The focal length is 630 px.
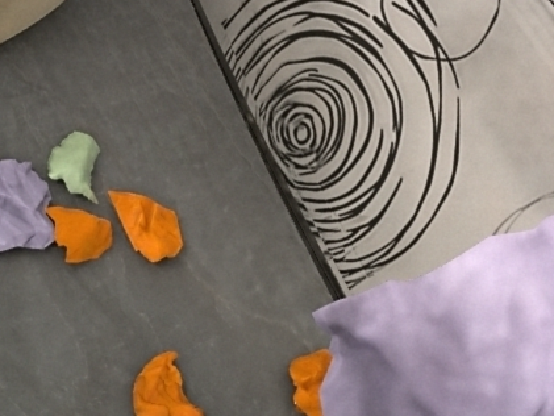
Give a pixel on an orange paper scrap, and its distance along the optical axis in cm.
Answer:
(158, 237), 43.3 cm

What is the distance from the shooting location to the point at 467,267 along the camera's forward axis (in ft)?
0.29

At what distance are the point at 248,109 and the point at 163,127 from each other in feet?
0.46

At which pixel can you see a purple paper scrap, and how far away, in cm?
(480, 398), 8.5 cm

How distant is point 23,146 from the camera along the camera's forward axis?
41.5 centimetres

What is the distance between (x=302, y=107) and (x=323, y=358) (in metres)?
0.26

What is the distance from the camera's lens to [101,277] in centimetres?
40.4

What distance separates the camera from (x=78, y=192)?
1.363ft

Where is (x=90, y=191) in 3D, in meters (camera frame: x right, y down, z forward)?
(-0.128, -0.010, 0.421)

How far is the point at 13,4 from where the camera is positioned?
39.1cm

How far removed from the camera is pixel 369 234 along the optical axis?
0.57 meters

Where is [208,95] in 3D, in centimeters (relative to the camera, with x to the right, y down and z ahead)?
(-6.5, -10.2, 57.7)

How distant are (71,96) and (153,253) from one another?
141mm

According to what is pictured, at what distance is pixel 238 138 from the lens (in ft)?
1.88

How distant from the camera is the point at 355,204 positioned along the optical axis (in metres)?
0.58
